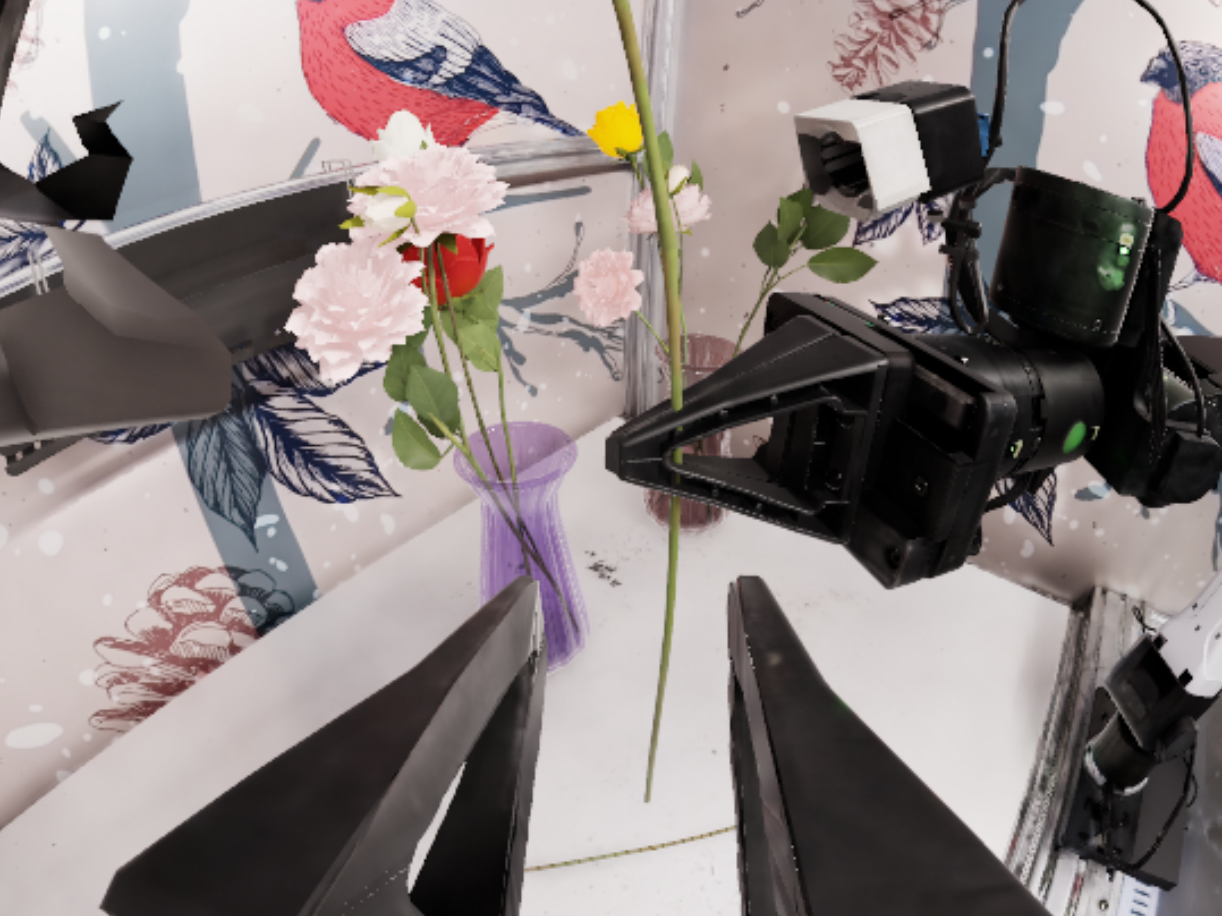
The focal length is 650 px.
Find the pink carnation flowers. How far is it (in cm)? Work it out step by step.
Pixel: (604, 289)
Edge pixels: (587, 317), (641, 298)
Apparent size = sqrt((641 - 587)^2 + (317 - 298)^2) = 57 px
Real size: about 5.7 cm
Distance from the camera = focal length * real size / apparent size = 650 * 5.7 / 57 = 65.0 cm
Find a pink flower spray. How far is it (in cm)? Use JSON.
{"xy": [411, 205], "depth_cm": 25.5}
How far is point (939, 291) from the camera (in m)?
0.685
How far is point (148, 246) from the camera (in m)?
0.321
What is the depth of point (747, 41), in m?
0.659
